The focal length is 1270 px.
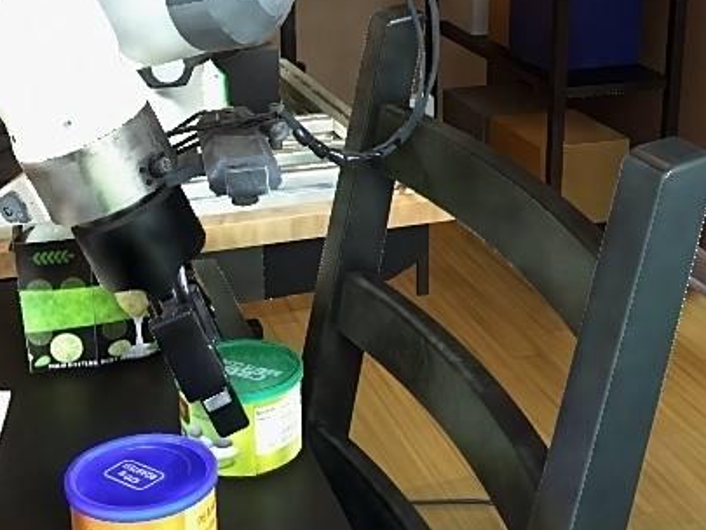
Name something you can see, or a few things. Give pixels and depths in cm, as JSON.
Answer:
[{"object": "black chair", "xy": [635, 297], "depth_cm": 58.3}]

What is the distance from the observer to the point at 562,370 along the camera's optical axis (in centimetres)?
264.0

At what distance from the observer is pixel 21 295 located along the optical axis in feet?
3.30

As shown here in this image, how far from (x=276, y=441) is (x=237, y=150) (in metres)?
0.21

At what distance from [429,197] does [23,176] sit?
25.9cm

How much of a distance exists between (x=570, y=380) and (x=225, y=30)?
31.5 cm

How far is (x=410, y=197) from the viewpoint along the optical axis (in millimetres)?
1457

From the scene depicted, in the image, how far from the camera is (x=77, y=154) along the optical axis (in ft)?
2.53

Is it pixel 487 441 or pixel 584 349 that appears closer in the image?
pixel 584 349

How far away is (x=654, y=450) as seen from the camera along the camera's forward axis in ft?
7.66

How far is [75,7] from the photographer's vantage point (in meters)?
0.75

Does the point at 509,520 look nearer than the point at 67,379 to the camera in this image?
Yes

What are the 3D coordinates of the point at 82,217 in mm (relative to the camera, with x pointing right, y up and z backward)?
(-164, 30, -790)

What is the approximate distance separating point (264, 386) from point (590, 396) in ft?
1.02

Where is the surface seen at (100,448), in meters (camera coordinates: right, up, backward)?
(-0.152, -0.110, -0.791)

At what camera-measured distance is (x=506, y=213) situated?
753 millimetres

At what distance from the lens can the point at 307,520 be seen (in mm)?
829

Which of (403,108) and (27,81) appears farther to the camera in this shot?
(403,108)
